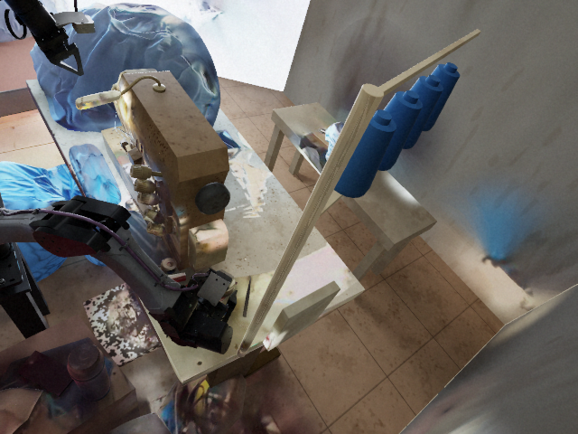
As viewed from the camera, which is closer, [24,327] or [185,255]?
[185,255]

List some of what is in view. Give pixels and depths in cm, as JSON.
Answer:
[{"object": "dark bottle", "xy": [96, 384], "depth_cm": 84.7}, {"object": "light blue fabric", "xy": [107, 191], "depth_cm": 100.2}, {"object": "dark maroon wallet", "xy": [50, 369], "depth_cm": 93.5}]

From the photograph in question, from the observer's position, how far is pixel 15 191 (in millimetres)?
1217

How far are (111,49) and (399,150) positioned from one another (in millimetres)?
971

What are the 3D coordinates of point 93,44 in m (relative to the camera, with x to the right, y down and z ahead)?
(-0.598, -0.526, 1.078)

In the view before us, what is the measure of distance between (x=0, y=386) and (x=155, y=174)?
2.338 feet

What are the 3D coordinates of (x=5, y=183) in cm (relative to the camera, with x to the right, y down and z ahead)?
(-99.0, -11.8, 123.1)

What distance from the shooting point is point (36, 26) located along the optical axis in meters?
0.77

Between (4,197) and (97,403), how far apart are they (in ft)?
2.46

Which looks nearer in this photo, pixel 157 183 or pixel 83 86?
pixel 157 183

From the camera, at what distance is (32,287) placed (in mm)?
1300

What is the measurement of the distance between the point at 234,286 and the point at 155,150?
385 millimetres

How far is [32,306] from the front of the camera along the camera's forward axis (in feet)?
3.17

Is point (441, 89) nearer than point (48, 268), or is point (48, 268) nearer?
point (441, 89)

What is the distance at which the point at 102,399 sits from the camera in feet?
3.09

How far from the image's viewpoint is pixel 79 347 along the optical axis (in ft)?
2.57

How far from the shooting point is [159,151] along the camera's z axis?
0.73 m

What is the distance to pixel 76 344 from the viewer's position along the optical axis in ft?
3.29
